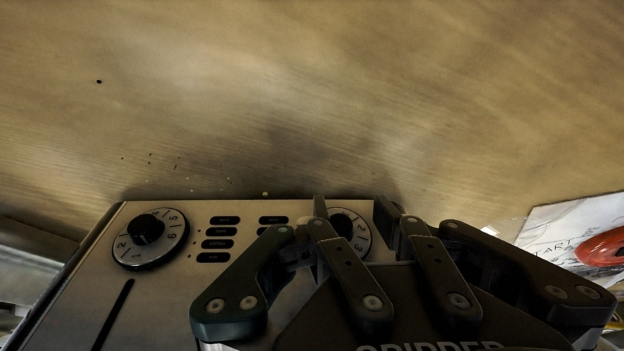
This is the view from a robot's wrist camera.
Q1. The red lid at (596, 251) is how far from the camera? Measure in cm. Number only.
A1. 27.7

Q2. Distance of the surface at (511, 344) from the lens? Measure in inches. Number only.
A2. 2.5

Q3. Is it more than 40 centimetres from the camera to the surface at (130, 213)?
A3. no

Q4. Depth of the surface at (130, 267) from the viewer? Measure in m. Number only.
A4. 0.158

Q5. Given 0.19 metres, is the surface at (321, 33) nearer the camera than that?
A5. yes

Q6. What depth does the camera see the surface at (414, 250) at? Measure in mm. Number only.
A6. 95

